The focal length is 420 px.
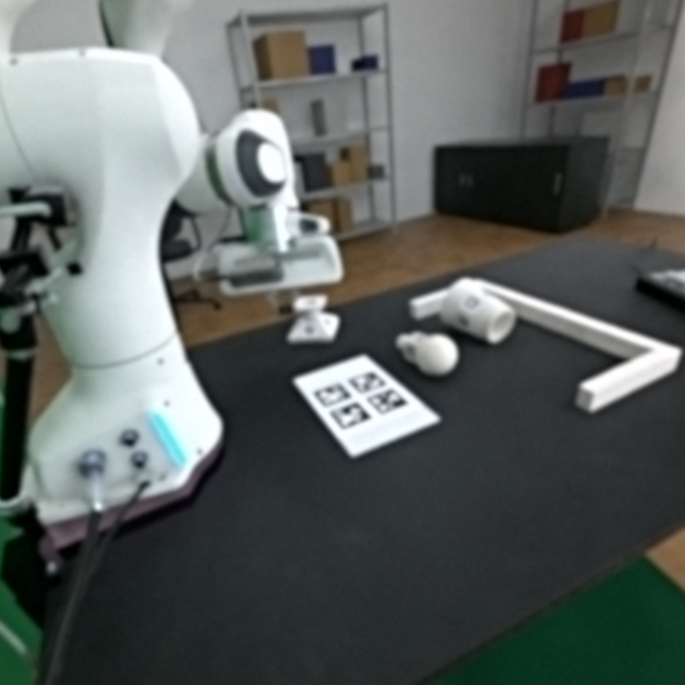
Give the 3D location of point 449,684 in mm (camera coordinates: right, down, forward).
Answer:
(234, 755, 872)

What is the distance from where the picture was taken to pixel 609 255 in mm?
1031

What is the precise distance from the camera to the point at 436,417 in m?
0.56

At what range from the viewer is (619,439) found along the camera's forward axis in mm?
493

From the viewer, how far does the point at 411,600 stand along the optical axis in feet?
1.13

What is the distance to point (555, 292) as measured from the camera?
88.1 cm

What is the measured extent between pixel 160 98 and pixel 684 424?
0.64 meters

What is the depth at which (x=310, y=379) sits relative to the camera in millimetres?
677

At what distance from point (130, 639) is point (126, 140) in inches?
16.19

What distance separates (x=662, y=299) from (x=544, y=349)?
280 mm

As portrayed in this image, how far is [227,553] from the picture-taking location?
403 millimetres

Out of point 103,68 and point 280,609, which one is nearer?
point 103,68

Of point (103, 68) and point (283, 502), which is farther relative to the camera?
point (283, 502)

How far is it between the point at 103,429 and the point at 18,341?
0.501 ft

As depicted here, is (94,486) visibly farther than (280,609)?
Yes

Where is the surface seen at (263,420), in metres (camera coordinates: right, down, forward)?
(-0.116, 0.116, 0.594)

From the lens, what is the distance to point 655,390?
22.33 inches
